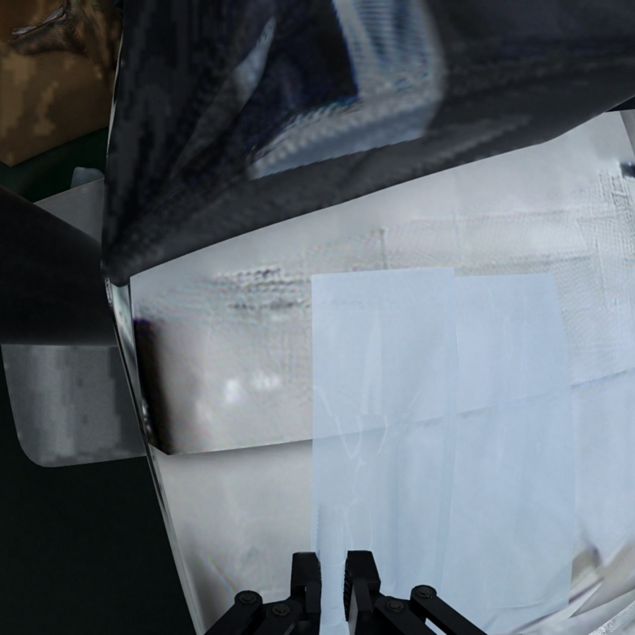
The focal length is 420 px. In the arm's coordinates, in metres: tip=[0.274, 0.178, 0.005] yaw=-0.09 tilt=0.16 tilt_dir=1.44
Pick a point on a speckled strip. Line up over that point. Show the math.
Speckled strip: pixel (628, 614)
Spot straight below the gripper: (320, 498)
Error right in the image: about 0.210 m
Error up in the image: about -0.115 m
Image right, in the arm's axes = (cos(yaw), sin(yaw)) = (cos(-0.09), sin(-0.09)) = (0.996, -0.090)
Image up, in the arm's axes = (-sin(yaw), cos(yaw)) = (0.090, 0.996)
Move = error right * image right + error up * image up = 0.210 * (0.996, -0.090) + (-0.115) * (0.090, 0.996) = (0.199, -0.133) m
Target = tip + move = (0.274, 0.178) + (0.199, -0.133) = (0.473, 0.045) m
Distance to move = sqrt(0.199^2 + (-0.133)^2) = 0.239 m
Lined up already (within 0.02 m)? 0.239 >= 0.02, so no
